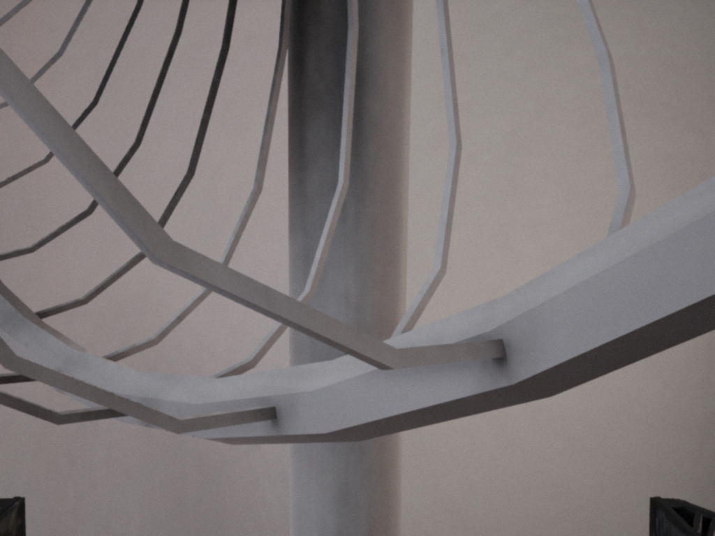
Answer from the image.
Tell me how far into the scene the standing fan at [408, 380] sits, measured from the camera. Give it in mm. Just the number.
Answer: 70
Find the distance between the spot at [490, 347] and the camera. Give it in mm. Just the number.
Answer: 60
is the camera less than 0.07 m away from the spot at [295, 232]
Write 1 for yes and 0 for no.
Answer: 0
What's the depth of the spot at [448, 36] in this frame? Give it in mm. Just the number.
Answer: 129
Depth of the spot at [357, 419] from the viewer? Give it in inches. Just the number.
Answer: 3
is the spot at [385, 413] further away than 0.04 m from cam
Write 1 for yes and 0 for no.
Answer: 1
